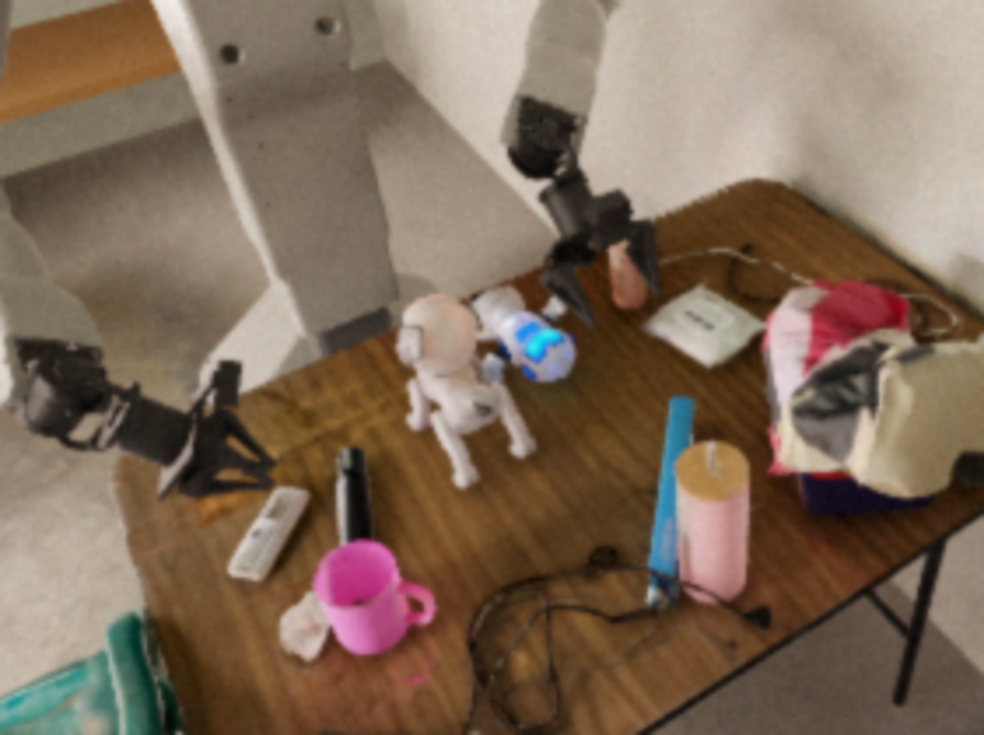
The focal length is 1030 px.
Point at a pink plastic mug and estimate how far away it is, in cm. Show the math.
Position in the image: (369, 621)
Opposite edges: (340, 546), (399, 638)
Span in pixels = √((399 − 340)² + (638 − 546)²) = 109 px
Real span ≈ 11.5 cm
Distance = focal length × real span ÷ span in pixels = 1030 × 11.5 ÷ 109 = 108.7 cm
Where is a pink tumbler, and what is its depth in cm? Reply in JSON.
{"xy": [709, 547], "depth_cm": 104.9}
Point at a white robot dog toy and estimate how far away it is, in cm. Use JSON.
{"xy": [425, 334], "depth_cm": 119.6}
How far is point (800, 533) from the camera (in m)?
1.186
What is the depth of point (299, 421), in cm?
135.5
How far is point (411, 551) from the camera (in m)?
1.193
